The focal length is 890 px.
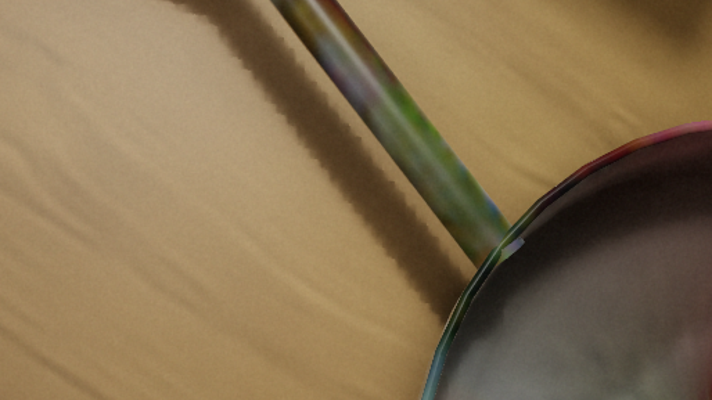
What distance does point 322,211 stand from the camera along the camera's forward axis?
0.843 ft

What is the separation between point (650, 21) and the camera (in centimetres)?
28.4

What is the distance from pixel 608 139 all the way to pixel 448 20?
61 mm

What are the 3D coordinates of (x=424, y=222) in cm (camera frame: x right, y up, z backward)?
(2.0, -0.7, -26.1)

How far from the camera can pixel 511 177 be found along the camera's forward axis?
0.268 m

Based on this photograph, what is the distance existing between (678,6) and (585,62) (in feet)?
0.124

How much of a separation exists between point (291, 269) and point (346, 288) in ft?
0.055

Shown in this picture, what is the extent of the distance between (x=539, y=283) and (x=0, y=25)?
170 mm

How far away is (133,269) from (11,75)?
64mm

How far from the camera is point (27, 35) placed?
0.831ft

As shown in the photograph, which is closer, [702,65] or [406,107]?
[406,107]

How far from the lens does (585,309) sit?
0.261 metres

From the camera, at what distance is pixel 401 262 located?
0.258 m

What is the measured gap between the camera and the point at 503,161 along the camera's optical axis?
10.55 inches

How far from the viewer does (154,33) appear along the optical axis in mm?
259

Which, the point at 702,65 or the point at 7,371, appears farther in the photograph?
the point at 702,65

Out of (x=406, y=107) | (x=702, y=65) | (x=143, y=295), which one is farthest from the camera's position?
(x=702, y=65)

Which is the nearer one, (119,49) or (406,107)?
(406,107)

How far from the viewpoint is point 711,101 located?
28.2 cm

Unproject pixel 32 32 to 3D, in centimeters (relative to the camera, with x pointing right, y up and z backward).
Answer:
(-9.1, 4.7, -25.4)

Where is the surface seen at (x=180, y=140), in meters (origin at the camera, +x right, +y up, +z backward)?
(-0.050, 0.017, -0.254)

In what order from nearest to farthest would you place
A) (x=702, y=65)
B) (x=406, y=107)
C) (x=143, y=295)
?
(x=406, y=107) < (x=143, y=295) < (x=702, y=65)
